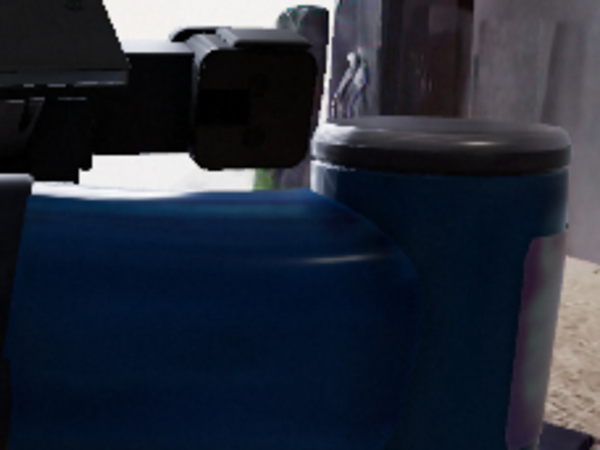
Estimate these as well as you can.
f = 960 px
need distance point [48, 393] to point [364, 93]
1. 3.530 m
2. 1.719 m
Answer: 2
Could you work out the distance between point [432, 101] and point [543, 138]?
1. 3.828 m
2. 0.840 m
3. 0.394 m
4. 1.794 m
Answer: 4
Guess how far point [364, 93] is from the lens.
1. 1.835 m
2. 0.914 m
Answer: 1
How far does point [35, 25] lie from the point of view of this shot?
1. 0.158 m
2. 0.038 m
3. 0.077 m
Answer: 1
How far are point [35, 25] and point [382, 256] from each other?
1. 0.038 m
2. 0.069 m
Answer: 2
